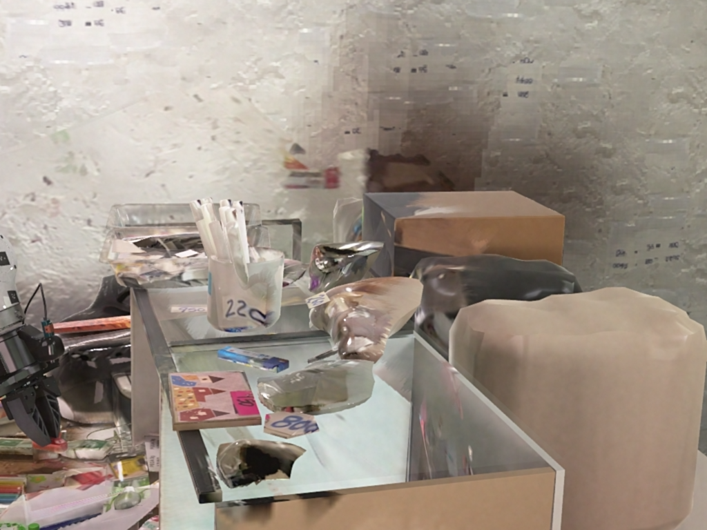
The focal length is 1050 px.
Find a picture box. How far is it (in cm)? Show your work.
Location: (192, 399)
Opposite edges: (170, 401), (254, 396)
Apparent size = sqrt((254 - 170)^2 + (401 - 396)^2) = 84 px
Physical size: about 7.4 cm
Distance from the camera = focal length * physical size / apparent size = 1050 * 7.4 / 84 = 92.5 cm
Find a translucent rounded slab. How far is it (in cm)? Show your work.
Location: (351, 386)
Opposite edges: (257, 393), (374, 382)
Apparent size = sqrt((374 - 257)^2 + (393 - 382)^2) = 118 px
Physical size: about 10.9 cm
Distance from the camera = focal length * physical size / apparent size = 1050 * 10.9 / 118 = 97.0 cm
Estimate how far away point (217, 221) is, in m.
1.12
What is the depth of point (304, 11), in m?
2.10
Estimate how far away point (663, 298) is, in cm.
250.3
